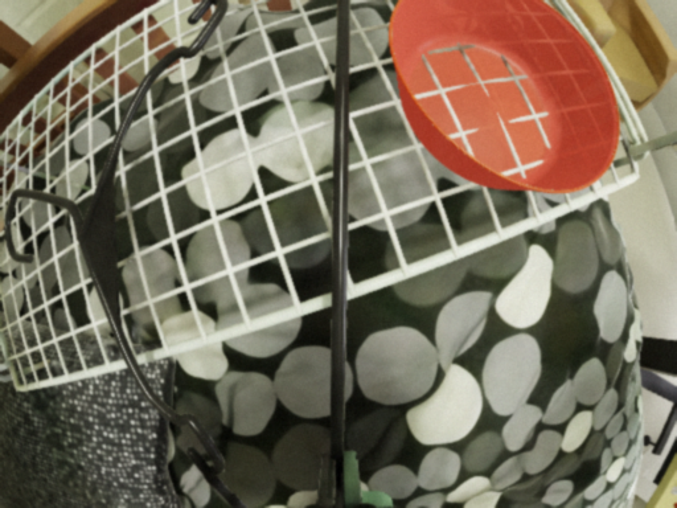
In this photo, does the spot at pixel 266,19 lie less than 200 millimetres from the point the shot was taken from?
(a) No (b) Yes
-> a
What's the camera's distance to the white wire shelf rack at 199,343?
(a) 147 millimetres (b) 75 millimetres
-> a
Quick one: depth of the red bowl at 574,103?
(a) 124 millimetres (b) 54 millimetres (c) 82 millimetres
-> a
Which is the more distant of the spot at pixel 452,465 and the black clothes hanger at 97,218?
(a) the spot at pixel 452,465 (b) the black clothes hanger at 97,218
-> a
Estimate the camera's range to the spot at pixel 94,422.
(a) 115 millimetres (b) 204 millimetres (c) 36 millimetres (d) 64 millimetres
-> b
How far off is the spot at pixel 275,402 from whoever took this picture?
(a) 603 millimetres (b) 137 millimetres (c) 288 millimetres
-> c
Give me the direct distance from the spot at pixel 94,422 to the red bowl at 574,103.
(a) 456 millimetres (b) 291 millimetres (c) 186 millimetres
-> a
